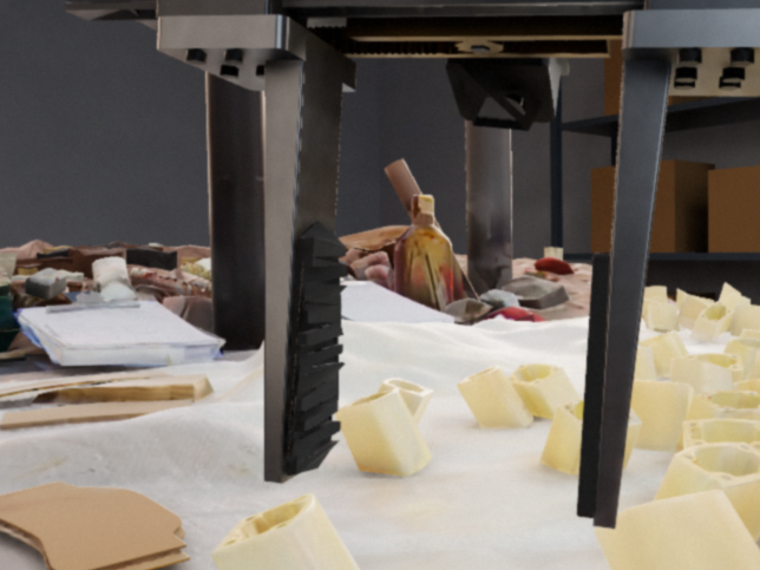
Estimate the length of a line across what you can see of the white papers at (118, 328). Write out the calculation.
Actual size ≈ 18.2 cm
Opposite edges: (21, 327), (205, 330)
Apparent size = √((205 - 21)² + (330 - 327)²) = 184 px
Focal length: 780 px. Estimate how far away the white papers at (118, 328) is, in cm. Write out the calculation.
Depth = focal length × actual size / apparent size = 780 × 18.2 / 184 = 77.2 cm
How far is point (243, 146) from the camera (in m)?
0.873
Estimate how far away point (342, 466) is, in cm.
38.8
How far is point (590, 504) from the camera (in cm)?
13.9
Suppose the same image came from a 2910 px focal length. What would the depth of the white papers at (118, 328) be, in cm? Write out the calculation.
Depth = focal length × actual size / apparent size = 2910 × 18.2 / 184 = 287.8 cm
